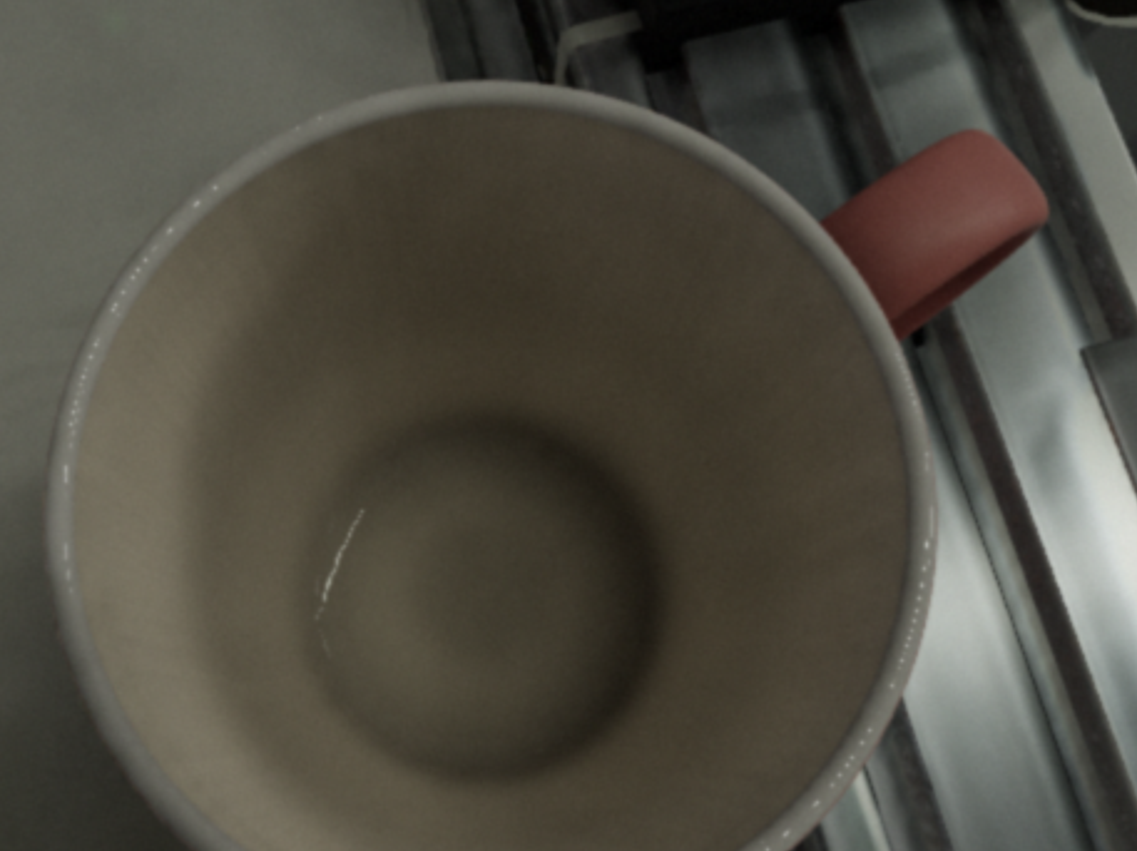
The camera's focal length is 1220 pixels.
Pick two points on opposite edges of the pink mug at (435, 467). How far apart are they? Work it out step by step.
Real size ≈ 8.2 cm
Edge pixels: (75, 360), (927, 613)
Size in the image = √((927 - 75)² + (613 - 360)²) = 889 px
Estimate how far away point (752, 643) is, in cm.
16.0
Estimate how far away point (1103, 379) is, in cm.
20.4
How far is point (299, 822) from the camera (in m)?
0.134
